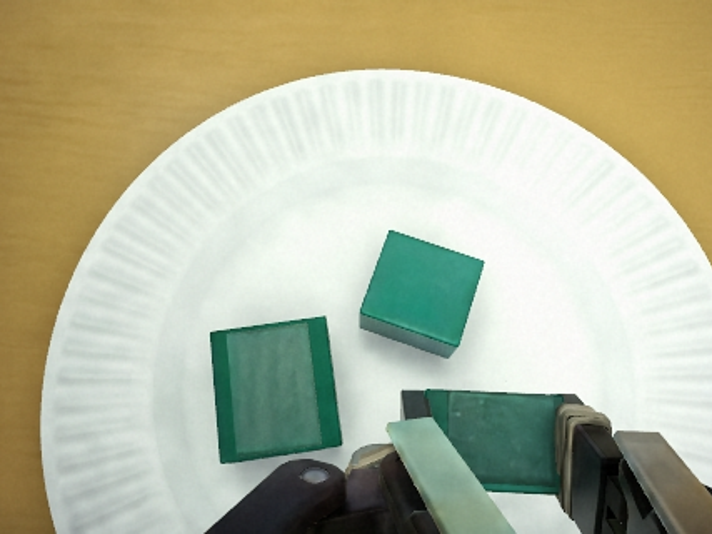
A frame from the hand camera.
How far off is the spot at (135,379) from whoever took this picture? A rough figure will do. Reply in plain English. I'd estimate 21 centimetres.
What is the true 3D distance from the green block at (426,304) to the spot at (561,167)? A rough figure will do. Reply in plain English. Approximately 8 centimetres.
Quick one: the green block at (426,304) nearer the lens than the spot at (5,277)? Return a boolean. true
Depth to the spot at (561,167), please. A rough figure will do. Reply in plain English. I'd estimate 23 centimetres.
What's the 3D distance the spot at (20,221) to the spot at (5,277)? A rough figure will do. Reply in plain English. 2 centimetres
What depth does the camera see the spot at (581,157) at? A rough figure will do. Reply in plain English. The depth is 23 centimetres.
Compute the depth of the spot at (20,221) in camera coordinates. A rough figure will do. Reply in plain English. Roughly 24 centimetres.
